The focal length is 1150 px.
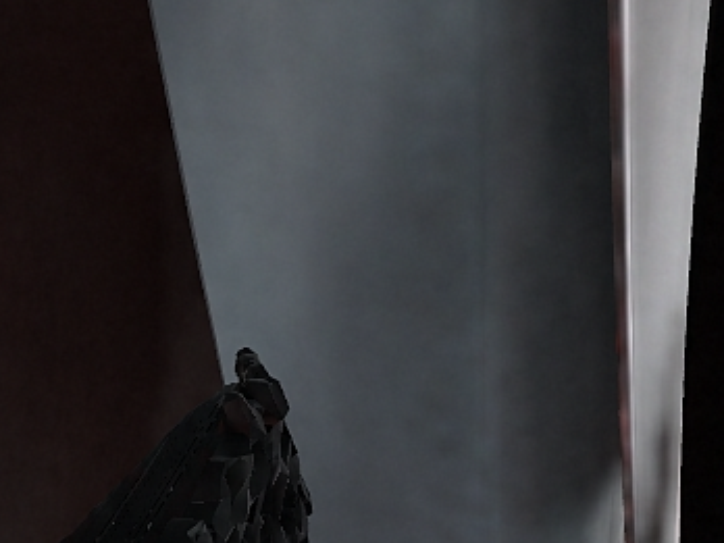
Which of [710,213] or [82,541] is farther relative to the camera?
[710,213]

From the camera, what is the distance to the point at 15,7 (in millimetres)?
698

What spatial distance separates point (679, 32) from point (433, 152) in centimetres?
4.5

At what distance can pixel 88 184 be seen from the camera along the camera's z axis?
2.612ft

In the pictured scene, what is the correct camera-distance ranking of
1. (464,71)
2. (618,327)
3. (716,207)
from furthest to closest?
(716,207) > (464,71) > (618,327)

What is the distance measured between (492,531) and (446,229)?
4.3 centimetres

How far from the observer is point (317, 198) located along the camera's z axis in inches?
4.37

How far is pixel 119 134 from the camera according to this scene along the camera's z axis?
2.728 ft

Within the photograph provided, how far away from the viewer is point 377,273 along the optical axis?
0.114m

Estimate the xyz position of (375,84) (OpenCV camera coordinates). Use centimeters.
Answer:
(0.1, -1.7, 10.2)

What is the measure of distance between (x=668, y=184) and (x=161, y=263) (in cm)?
86.8

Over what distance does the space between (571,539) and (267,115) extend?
0.064 meters

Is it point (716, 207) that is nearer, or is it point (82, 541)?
point (82, 541)

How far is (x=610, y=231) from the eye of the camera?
0.110m

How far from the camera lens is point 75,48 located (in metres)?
0.766

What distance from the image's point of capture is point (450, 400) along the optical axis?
122 millimetres

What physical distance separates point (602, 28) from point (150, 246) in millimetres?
817

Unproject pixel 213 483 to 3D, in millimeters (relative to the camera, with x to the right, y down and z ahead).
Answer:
(-8, 12, 64)

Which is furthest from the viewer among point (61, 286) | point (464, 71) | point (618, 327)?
point (61, 286)

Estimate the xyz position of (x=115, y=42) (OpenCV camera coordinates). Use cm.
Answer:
(-16.9, -15.8, 81.4)

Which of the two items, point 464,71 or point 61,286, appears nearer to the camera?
point 464,71

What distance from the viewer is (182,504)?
0.063 metres
